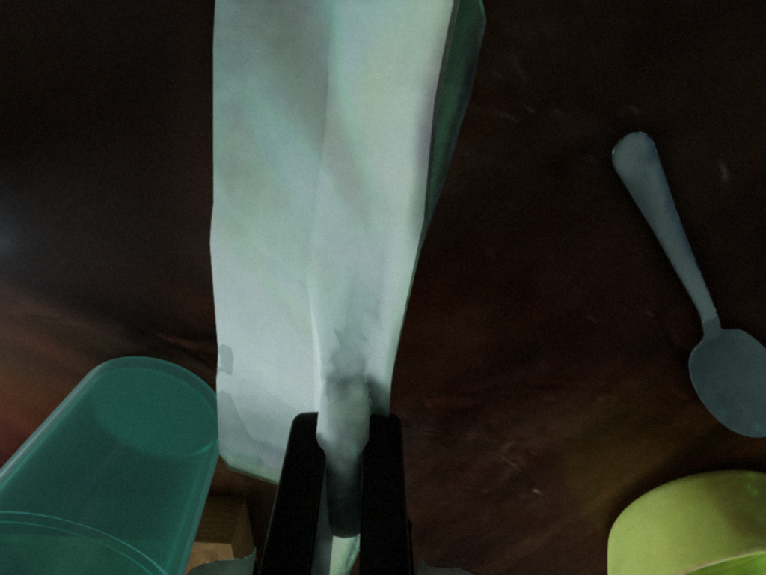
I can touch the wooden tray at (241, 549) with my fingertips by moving 6.5 cm left, 17.3 cm down and 8.9 cm forward.
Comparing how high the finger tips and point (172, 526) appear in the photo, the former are higher.
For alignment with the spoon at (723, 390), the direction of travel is right.
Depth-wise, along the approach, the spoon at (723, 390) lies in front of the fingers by 8.5 cm.
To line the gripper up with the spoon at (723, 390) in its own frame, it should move 14.1 cm right and 6.2 cm down.
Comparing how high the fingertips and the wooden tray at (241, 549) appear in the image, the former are higher.
